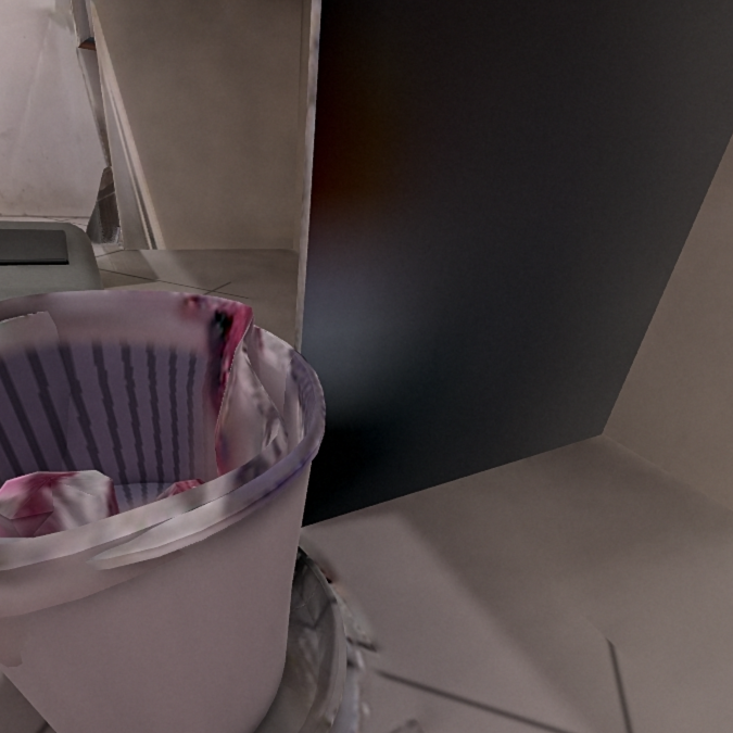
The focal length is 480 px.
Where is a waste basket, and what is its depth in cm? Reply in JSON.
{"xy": [113, 463], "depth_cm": 38.3}
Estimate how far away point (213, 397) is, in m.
0.351
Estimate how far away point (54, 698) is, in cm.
23.7
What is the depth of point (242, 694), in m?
0.297
